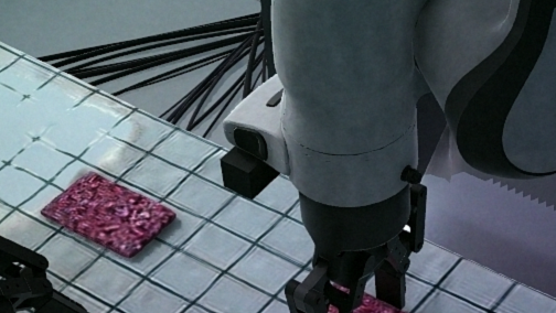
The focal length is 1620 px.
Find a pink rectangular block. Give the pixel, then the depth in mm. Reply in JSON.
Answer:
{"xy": [92, 202], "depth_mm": 1321}

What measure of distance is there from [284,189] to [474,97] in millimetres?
418

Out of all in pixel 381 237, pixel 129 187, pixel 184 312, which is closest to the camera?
pixel 381 237

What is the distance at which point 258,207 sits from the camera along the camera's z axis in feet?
4.30

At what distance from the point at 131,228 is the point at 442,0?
41.2cm

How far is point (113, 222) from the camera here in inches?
51.24

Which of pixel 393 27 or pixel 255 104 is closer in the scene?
pixel 393 27

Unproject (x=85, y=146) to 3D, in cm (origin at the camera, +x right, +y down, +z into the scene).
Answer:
(-16.5, -0.9, 138.5)

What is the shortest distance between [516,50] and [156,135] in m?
0.54

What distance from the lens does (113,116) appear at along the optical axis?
141.2 cm

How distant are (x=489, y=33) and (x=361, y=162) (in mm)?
133

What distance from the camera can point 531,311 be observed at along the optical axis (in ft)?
3.94

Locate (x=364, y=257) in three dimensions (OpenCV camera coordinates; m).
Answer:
(0.059, 0.069, 1.107)

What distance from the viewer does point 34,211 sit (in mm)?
1328

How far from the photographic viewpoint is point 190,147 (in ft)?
4.50

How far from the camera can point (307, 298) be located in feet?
3.56

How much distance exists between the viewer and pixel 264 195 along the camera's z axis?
1320 mm

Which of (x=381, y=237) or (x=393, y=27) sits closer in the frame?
(x=393, y=27)
